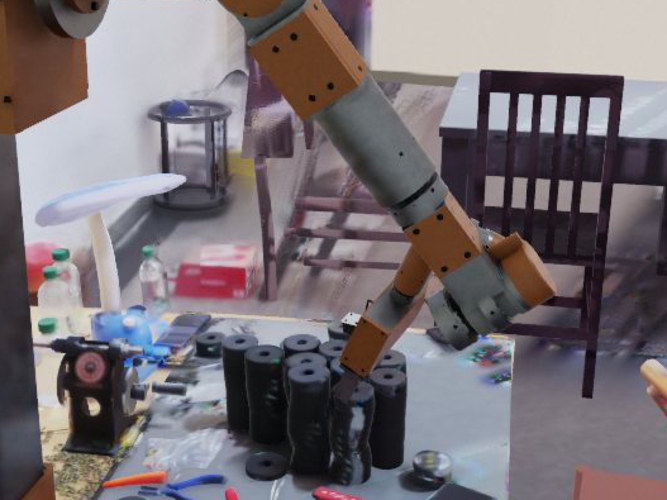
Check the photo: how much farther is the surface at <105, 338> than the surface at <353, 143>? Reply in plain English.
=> By about 3.4 feet.
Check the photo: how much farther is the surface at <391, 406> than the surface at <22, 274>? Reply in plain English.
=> By about 1.4 feet.
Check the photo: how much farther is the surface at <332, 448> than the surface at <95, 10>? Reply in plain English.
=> By about 1.9 feet.
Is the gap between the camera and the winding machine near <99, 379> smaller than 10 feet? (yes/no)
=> Yes.
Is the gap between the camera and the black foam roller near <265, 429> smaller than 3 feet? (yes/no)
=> No.
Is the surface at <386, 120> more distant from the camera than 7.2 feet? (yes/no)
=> No.
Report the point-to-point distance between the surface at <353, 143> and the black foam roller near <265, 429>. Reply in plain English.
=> 2.8 feet
